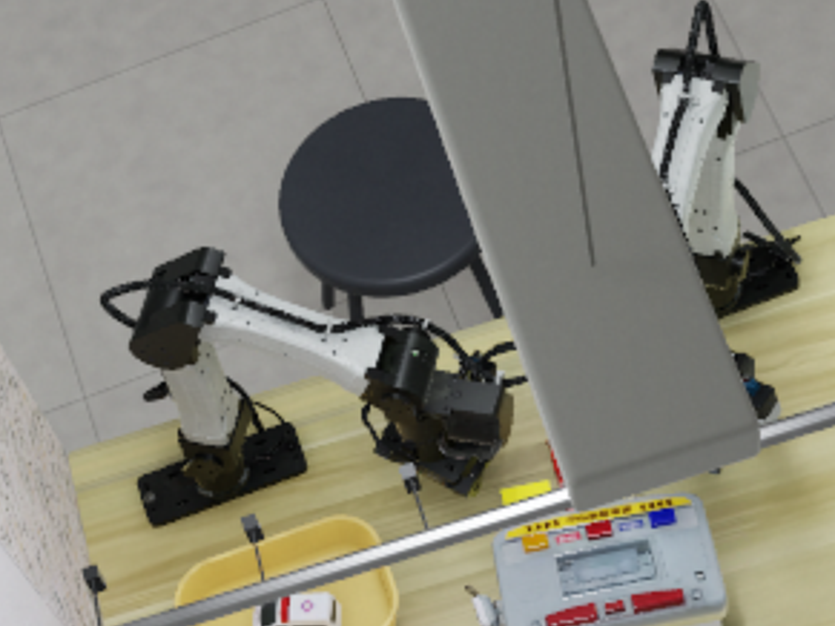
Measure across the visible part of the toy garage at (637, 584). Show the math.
True span: about 23.3 cm
Edge pixels: (502, 612), (719, 568)
Span in the image = sqrt((719 - 502)^2 + (612 - 568)^2) = 221 px
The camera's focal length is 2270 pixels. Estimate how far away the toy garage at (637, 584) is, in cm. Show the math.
Depth = focal length * true span / span in the image = 2270 * 23.3 / 221 = 239.3 cm
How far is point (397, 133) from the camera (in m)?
3.212
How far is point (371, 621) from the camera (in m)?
2.585
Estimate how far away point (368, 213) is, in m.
3.162
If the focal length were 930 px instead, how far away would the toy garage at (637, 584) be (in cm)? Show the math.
Depth = focal length * true span / span in the image = 930 * 23.3 / 221 = 98.0 cm
